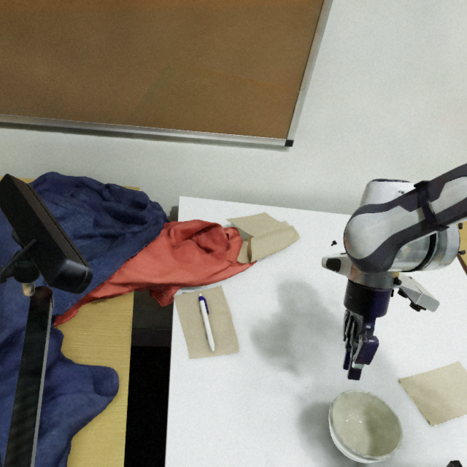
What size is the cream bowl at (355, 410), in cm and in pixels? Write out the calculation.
True size ~ 13.2 cm
Edge pixels: (329, 426), (402, 426)
Size in the image = 402 - 329 = 73 px
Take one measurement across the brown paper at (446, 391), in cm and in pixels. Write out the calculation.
True size ~ 11.3 cm
Edge pixels: (438, 367), (455, 417)
Size in the image = sqrt((455 - 438)**2 + (417 - 367)**2) = 53 px
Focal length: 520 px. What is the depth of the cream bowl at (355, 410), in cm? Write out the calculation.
Depth = focal length * true size / size in the image = 520 * 13.2 / 73 = 94.0 cm
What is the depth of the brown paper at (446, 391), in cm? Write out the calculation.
Depth = focal length * true size / size in the image = 520 * 11.3 / 53 = 110.9 cm
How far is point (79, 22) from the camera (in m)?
1.107
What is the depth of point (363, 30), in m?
1.173
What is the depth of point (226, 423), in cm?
94.0
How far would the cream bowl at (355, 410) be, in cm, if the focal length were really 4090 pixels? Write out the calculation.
Depth = focal length * true size / size in the image = 4090 * 13.2 / 73 = 739.6 cm
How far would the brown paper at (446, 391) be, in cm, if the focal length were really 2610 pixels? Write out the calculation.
Depth = focal length * true size / size in the image = 2610 * 11.3 / 53 = 556.5 cm
